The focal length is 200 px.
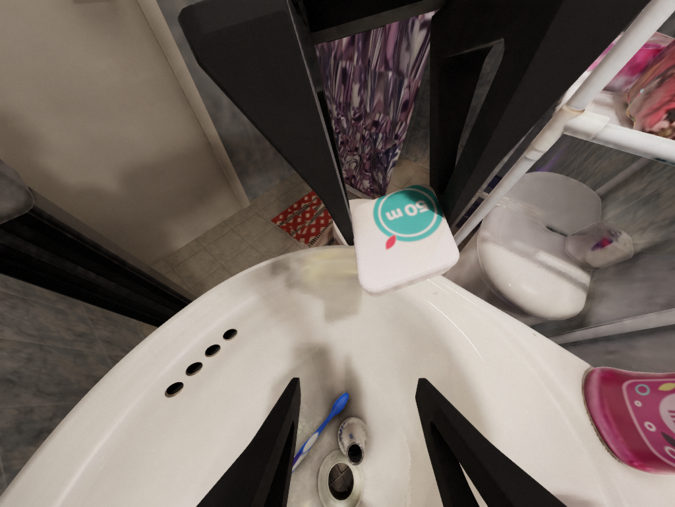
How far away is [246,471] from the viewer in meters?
0.051

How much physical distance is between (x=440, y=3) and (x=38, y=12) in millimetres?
1185

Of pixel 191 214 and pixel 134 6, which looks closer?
pixel 134 6

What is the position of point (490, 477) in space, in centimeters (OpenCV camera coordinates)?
(3.9, 5.7, 5.1)

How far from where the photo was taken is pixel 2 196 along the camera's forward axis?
197 millimetres

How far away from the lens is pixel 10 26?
557 millimetres

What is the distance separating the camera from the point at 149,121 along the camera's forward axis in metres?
0.865

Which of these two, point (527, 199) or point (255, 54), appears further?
point (527, 199)

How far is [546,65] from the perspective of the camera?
0.041m

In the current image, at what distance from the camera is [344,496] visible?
0.263 meters

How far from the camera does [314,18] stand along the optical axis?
0.213ft

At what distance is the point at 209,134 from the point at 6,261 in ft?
3.288

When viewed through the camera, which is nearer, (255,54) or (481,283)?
(255,54)

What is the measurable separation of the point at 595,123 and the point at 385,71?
3.227ft

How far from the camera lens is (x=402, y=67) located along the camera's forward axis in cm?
82.4

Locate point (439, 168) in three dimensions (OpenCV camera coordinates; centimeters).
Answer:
(4.3, -3.6, 8.6)

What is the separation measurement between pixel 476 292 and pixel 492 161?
0.493 metres
